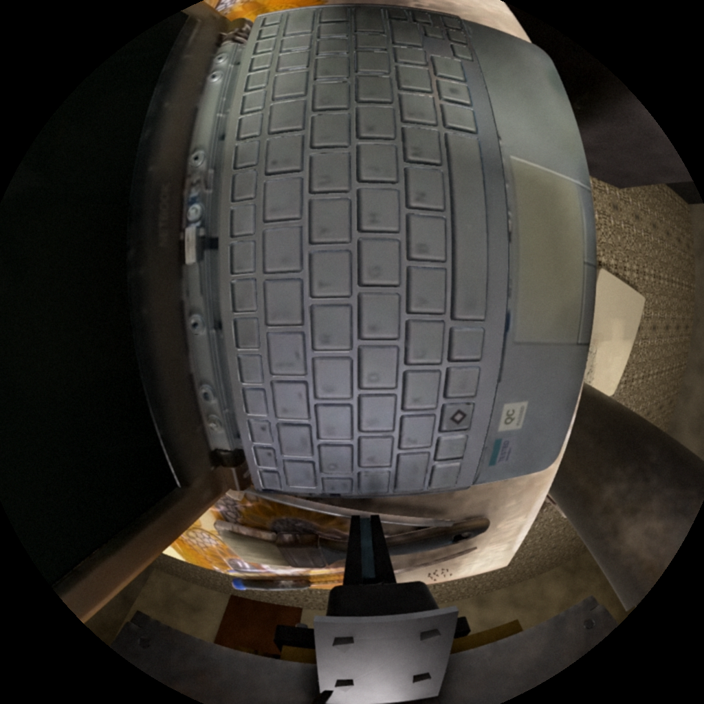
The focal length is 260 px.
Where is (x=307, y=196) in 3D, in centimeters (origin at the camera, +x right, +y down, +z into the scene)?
(-1.6, -5.5, 8.1)

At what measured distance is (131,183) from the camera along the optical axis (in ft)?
0.181

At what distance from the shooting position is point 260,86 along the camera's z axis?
65 mm

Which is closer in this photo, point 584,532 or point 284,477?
point 284,477

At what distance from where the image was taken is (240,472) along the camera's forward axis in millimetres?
115

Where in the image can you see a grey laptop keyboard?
[469, 269]

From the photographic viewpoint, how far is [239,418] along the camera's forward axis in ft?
0.341

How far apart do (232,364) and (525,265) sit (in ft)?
0.405

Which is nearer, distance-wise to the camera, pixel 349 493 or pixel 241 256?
pixel 241 256

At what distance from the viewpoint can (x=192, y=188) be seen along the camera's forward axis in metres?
0.079

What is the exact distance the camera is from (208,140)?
0.073 meters

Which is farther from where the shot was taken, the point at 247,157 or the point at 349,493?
the point at 349,493

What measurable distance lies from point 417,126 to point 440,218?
4.0 centimetres

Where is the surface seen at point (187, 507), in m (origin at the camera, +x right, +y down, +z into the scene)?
(-0.075, 0.071, 0.089)

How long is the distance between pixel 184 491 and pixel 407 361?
111 millimetres

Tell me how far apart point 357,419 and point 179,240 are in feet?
0.334

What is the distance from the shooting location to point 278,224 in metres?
0.083

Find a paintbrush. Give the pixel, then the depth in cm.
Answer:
(320, 546), 14.7 cm

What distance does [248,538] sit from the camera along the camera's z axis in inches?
5.88
